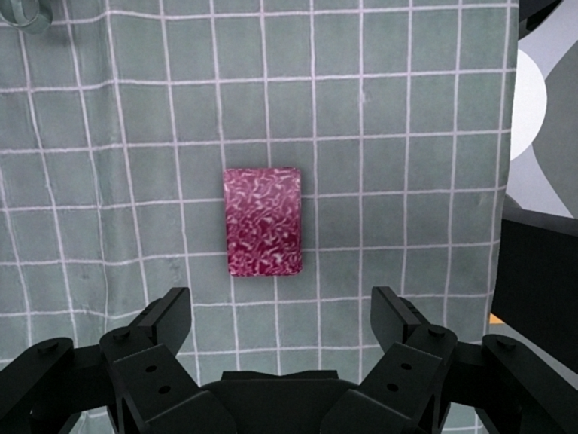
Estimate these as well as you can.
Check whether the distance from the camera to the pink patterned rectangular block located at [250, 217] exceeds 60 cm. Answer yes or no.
no
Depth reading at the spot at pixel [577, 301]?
31.4 cm
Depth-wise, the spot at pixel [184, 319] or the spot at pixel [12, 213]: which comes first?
the spot at pixel [184, 319]
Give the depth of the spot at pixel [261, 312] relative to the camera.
27.2 cm
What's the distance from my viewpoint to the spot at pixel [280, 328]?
27.4 cm
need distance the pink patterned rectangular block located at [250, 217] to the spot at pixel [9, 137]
20.7 cm
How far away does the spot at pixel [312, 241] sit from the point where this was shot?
26.1 cm
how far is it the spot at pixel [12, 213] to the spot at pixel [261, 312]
22.8 cm
